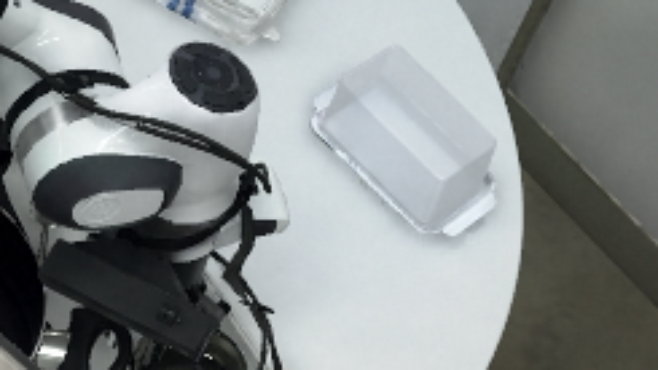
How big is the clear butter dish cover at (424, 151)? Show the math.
Real size ~ 15.9 cm
Edge pixels: (346, 74), (471, 198)
Size in pixels = sqrt((471 - 346)**2 + (198 - 74)**2) = 176 px
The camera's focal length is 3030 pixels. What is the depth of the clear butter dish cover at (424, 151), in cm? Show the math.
Distance from the camera = focal length * real size / size in pixels = 3030 * 15.9 / 176 = 273.7 cm
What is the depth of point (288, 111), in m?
2.709
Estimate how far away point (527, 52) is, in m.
3.558
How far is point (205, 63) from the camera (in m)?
2.229
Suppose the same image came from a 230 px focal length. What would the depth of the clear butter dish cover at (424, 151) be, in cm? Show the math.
Distance from the camera = focal length * real size / size in pixels = 230 * 15.9 / 176 = 20.8 cm
